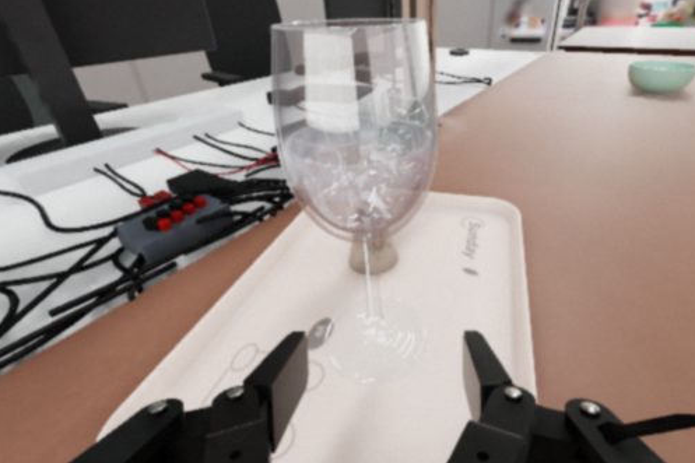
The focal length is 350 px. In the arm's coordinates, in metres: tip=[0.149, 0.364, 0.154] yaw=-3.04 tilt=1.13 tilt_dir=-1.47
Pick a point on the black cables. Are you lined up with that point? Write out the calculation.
Black cables: at (94, 304)
Where the gripper would land if lowered vertically: (392, 440)
Offset right in the picture ≈ -0.232 m
Offset up in the picture ≈ 0.091 m
Picture right, in the arm's axes = (cos(yaw), sin(yaw)) = (cos(-3.04), sin(-3.04)) = (-0.995, -0.101)
Picture up, in the arm's axes = (-sin(yaw), cos(yaw)) = (0.101, -0.995)
Move = offset right × picture right + offset up × picture up = -0.232 × (-0.995, -0.101) + 0.091 × (0.101, -0.995) = (0.240, -0.067) m
New position = tip + move = (0.149, 0.364) + (0.240, -0.067) = (0.389, 0.297) m
Distance to move = √(0.240² + (-0.067)²) = 0.249 m
Lined up (within 0.02 m)? 0.249 ≥ 0.02, so no
